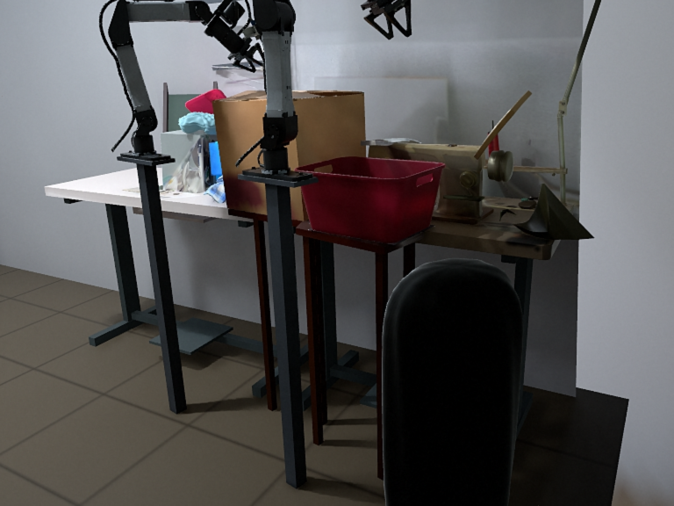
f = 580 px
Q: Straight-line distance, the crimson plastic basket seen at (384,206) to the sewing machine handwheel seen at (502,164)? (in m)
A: Looks like 0.40 m.
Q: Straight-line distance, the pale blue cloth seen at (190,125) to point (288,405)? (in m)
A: Looks like 1.16 m.
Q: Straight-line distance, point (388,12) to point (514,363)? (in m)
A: Looks like 0.84 m.
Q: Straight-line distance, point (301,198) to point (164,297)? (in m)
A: Looks like 0.63 m.
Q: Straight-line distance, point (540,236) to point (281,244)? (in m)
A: Looks like 0.69 m.
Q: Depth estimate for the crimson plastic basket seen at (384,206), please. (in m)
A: Maybe 1.46 m.
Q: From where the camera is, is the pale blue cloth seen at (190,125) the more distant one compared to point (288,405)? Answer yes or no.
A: Yes
